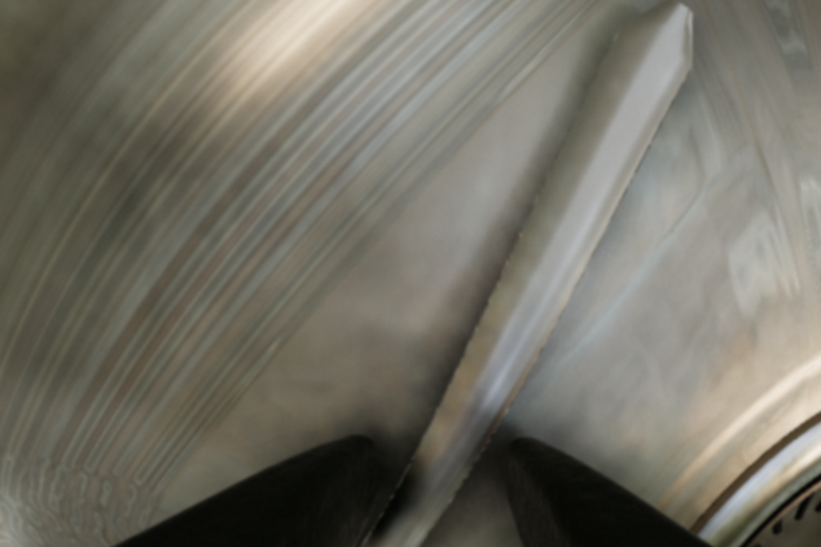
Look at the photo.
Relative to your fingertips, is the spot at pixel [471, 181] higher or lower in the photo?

higher

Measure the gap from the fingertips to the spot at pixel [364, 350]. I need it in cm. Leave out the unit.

2.3

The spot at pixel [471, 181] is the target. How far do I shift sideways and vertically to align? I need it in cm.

right: 0.5, up: 4.6

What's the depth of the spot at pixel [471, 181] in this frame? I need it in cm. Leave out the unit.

7.9

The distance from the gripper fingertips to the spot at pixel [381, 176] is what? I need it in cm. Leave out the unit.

5.0

